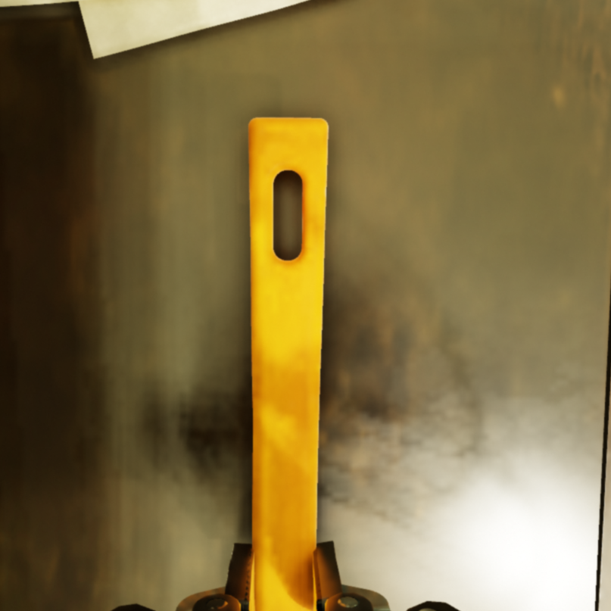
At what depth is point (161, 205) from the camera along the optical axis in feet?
0.675

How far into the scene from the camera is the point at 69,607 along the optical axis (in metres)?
0.220

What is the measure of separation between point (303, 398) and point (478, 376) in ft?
0.226

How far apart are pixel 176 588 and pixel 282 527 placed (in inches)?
2.37

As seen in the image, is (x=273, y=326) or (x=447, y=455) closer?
(x=273, y=326)

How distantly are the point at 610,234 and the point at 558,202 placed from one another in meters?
0.021

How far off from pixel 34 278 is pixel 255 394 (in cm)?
8.6

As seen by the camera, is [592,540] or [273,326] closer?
[273,326]

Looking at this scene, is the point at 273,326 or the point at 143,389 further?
the point at 143,389

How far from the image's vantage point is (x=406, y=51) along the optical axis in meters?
0.204

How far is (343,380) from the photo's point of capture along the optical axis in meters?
0.215

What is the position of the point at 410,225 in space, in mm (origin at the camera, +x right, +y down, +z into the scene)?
(35, -27, 210)

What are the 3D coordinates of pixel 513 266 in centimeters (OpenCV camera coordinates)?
(7.0, -1.3, 21.3)

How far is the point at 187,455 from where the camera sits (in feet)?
0.707

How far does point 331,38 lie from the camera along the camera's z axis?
202 millimetres

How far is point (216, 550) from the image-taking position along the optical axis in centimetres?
22.0

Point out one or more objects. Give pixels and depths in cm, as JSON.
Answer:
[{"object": "spatula", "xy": [288, 309], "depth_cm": 18.0}]

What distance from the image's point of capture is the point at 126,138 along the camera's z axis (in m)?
0.203
